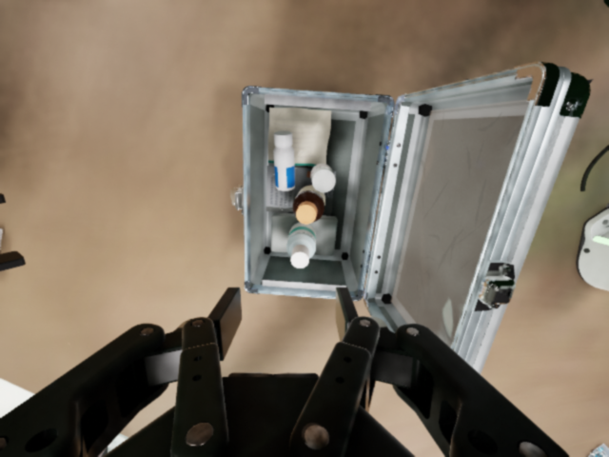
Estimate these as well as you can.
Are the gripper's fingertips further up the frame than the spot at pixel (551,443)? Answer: yes
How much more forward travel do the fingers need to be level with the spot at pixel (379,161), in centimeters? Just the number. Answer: 16.1
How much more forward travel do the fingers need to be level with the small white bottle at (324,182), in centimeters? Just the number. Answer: 22.1
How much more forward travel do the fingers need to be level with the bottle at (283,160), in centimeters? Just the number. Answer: 22.7
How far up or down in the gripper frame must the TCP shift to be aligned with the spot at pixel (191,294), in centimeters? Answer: 15.4 down
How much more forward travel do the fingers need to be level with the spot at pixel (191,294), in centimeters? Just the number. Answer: 32.2
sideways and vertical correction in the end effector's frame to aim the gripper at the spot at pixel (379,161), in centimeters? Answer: 9.1 right, 8.8 up
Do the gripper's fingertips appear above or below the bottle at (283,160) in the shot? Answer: below
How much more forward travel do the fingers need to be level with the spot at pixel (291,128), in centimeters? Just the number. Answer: 24.1
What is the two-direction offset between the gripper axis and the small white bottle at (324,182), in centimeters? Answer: 3.3 right, 6.2 up
